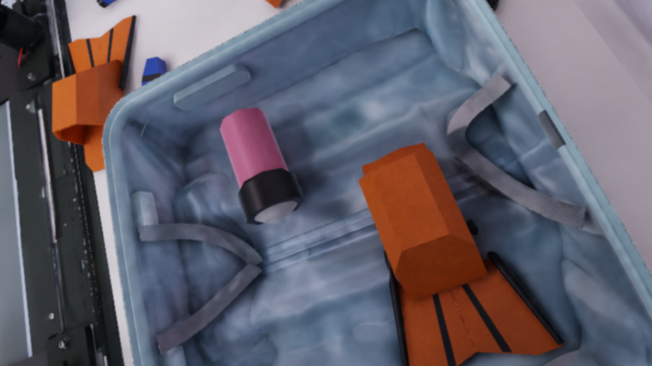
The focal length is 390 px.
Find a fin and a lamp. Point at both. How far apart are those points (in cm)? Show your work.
Fin: at (441, 248), depth: about 34.3 cm
Lamp: at (265, 177), depth: about 40.7 cm
Gap in the image plane: about 17.4 cm
Depth gap = 40.7 - 34.3 = 6.4 cm
Distance = sqrt(gap in the image plane^2 + depth gap^2) = sqrt(17.4^2 + 6.4^2) = 18.5 cm
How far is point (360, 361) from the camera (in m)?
0.401
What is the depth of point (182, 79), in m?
0.437
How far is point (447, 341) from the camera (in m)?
0.372
